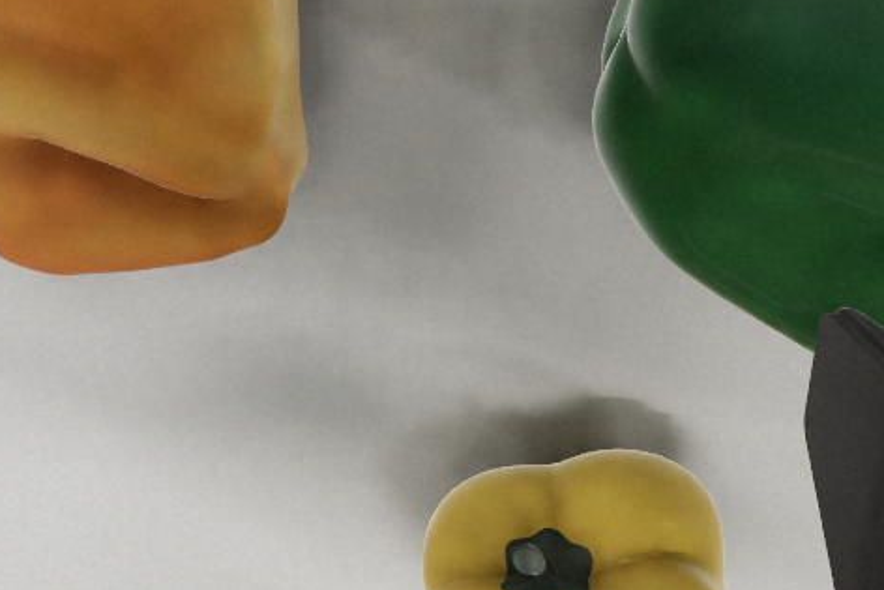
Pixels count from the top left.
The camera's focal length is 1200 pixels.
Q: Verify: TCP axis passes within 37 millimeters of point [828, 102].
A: No.
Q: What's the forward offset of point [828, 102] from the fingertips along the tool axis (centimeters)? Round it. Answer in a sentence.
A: In the pointing direction, the distance still to close between the jaws and point [828, 102] is 5 centimeters.
